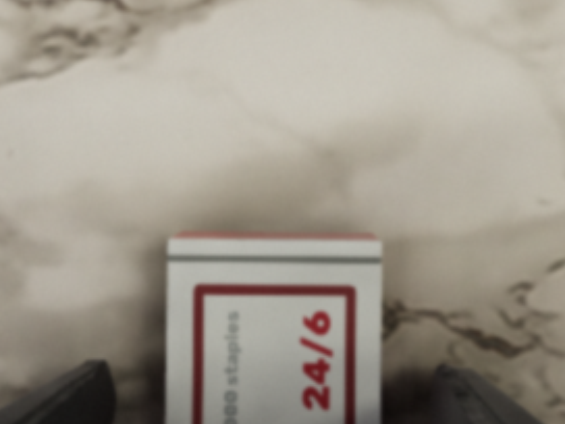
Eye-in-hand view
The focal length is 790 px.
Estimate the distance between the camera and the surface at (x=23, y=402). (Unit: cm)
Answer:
approximately 11.7 cm
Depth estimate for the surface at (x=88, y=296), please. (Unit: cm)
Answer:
approximately 15.2 cm
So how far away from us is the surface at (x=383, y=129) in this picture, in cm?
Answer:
approximately 14.8 cm
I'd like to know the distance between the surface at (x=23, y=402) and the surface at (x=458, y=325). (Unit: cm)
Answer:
approximately 7.8 cm
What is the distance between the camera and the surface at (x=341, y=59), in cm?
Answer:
approximately 14.8 cm
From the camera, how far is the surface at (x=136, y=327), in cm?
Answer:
approximately 15.2 cm
